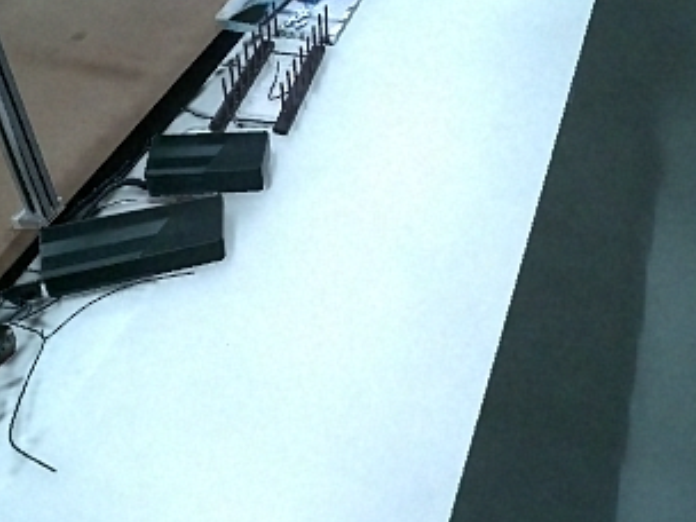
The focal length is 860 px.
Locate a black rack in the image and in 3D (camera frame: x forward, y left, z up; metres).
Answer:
(289, 115), at (1.688, 0.112, 0.279)

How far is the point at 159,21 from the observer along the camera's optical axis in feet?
6.46

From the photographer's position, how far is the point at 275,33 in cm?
189.4

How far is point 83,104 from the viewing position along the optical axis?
5.700 ft

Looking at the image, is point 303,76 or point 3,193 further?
point 303,76

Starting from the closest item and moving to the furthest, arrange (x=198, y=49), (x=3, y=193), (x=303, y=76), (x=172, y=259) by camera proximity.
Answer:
(x=172, y=259) → (x=3, y=193) → (x=303, y=76) → (x=198, y=49)

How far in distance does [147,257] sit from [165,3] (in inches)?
34.89

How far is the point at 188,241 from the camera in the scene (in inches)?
54.67

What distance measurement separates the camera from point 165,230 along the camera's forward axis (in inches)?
55.49

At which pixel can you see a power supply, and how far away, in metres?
(191, 225), 1.416 metres

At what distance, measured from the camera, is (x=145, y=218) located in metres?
1.43

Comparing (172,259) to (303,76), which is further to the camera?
(303,76)

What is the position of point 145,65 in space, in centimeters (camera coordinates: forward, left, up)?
(183.8, 41.8, 40.4)

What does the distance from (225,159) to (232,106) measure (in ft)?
0.72

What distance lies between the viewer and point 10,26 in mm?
1961

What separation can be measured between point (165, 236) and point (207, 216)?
0.08 m

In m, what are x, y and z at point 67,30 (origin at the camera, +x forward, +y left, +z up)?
(1.944, 0.609, 0.499)

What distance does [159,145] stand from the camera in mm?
1565

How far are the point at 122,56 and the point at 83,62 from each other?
0.08m
